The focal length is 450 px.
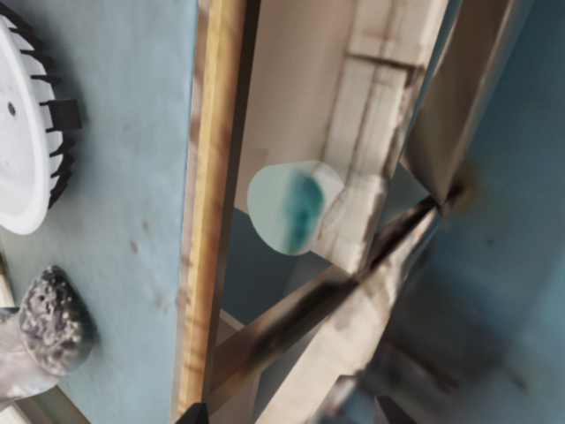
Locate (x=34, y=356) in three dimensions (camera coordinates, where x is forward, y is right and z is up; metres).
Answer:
(0.343, -0.187, -0.109)

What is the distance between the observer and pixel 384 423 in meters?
0.092

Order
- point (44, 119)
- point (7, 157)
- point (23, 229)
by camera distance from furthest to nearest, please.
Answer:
point (7, 157) → point (23, 229) → point (44, 119)

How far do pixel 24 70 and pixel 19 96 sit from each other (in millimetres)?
66

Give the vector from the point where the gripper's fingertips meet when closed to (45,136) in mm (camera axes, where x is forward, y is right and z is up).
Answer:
(147, -134, 90)

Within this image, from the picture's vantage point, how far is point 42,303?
35.1 cm

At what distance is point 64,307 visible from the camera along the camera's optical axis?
0.349 m

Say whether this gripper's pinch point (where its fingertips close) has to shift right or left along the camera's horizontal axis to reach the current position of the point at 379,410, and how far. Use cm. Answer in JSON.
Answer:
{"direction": "right", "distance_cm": 1.9}

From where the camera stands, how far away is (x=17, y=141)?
0.322m

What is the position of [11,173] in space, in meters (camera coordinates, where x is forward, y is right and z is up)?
(0.346, -0.206, 0.029)

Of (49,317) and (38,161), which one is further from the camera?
(49,317)

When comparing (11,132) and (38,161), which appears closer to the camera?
(38,161)

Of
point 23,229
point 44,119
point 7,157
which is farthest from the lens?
point 7,157

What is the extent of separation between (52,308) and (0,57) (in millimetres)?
183

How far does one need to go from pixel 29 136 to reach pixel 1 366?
0.177 meters

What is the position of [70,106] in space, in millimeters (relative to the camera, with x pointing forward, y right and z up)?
(263, -123, 61)

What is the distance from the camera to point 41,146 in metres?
0.254

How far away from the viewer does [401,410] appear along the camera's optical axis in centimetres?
9.3

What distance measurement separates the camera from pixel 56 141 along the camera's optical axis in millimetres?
274

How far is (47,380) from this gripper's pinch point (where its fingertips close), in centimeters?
31.6

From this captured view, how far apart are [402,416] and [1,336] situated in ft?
1.192

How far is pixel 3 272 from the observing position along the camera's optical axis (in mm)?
446

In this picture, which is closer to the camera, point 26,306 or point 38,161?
point 38,161

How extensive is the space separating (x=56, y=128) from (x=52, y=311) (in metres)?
0.156

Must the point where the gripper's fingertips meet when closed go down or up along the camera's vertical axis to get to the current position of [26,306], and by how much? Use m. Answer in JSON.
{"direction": "down", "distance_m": 0.024}

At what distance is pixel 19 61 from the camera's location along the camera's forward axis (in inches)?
9.51

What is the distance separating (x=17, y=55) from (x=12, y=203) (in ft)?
0.422
